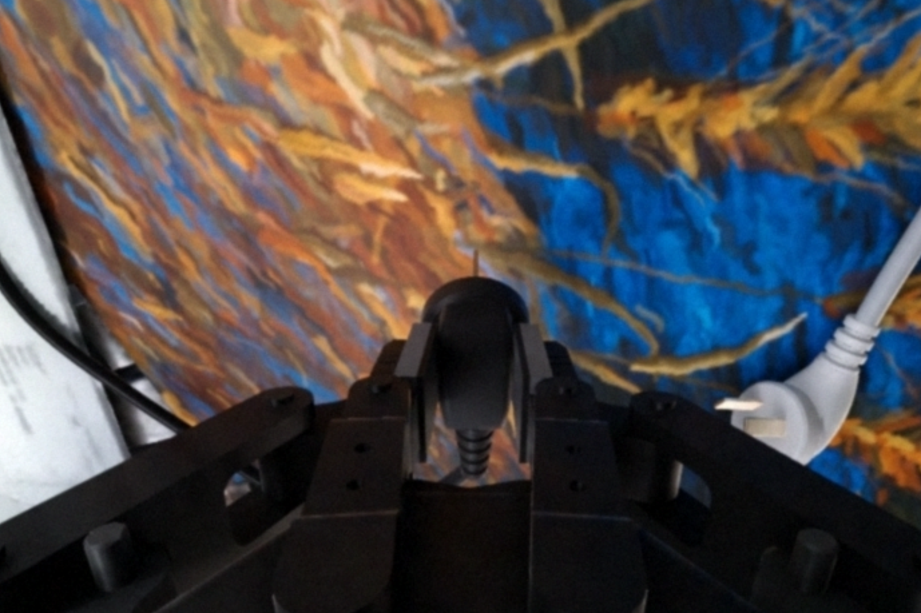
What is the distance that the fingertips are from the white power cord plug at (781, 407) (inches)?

4.5 inches

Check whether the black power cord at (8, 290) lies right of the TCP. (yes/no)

no

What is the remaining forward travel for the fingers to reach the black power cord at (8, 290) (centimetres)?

7.9 centimetres

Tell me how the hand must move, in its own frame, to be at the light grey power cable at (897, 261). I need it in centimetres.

right: 13.0 centimetres, up: 2.1 centimetres and forward: 3.0 centimetres

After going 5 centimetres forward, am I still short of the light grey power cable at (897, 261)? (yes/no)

no

